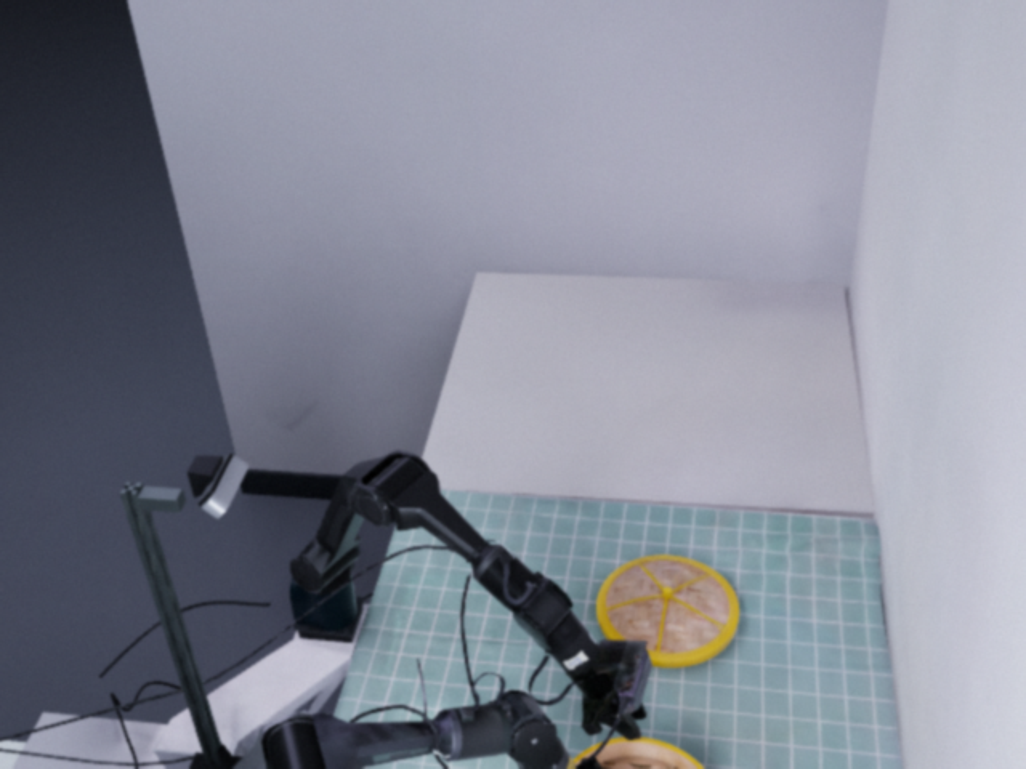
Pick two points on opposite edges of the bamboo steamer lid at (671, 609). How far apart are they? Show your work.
True size: about 21.8 cm
Edge pixels: (611, 575), (728, 643)
Apparent size = sqrt((728 - 611)^2 + (643 - 575)^2) = 135 px
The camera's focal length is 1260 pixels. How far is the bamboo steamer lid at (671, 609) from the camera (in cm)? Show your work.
Distance from the camera = focal length * true size / apparent size = 1260 * 21.8 / 135 = 203.5 cm
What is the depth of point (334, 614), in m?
1.921
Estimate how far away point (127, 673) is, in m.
2.887
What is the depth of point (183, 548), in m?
3.207
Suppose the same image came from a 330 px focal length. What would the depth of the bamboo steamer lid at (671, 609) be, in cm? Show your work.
Distance from the camera = focal length * true size / apparent size = 330 * 21.8 / 135 = 53.3 cm
